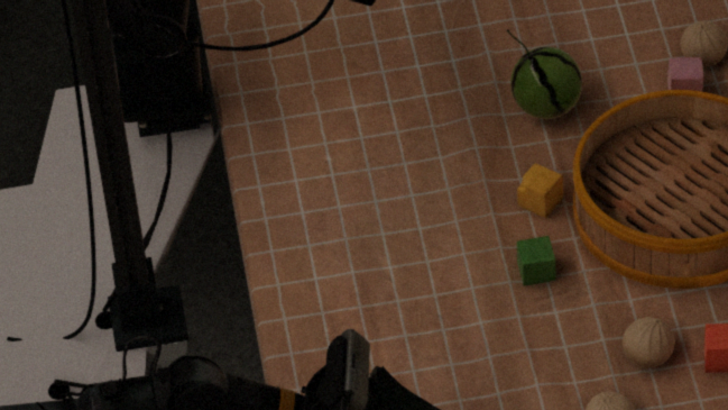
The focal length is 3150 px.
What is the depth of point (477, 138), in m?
3.354
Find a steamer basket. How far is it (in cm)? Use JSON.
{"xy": [627, 255], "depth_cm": 320.1}
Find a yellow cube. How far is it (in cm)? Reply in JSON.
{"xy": [534, 185], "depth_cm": 326.6}
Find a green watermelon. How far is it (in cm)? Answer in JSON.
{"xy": [541, 97], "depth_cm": 332.3}
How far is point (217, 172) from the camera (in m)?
4.394
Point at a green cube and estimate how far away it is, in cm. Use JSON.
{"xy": [533, 272], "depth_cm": 320.8}
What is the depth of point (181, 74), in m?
3.351
